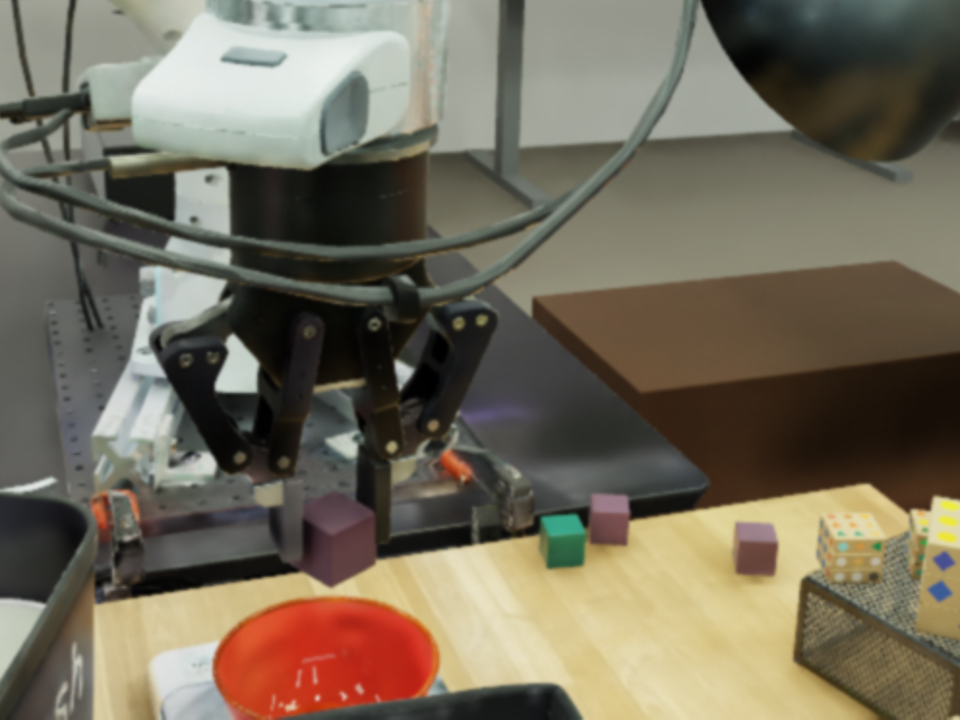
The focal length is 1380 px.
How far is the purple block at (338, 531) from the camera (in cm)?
57.0
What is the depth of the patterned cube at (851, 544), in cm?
77.7
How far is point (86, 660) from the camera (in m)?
0.621
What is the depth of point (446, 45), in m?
0.494
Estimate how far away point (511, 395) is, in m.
1.177
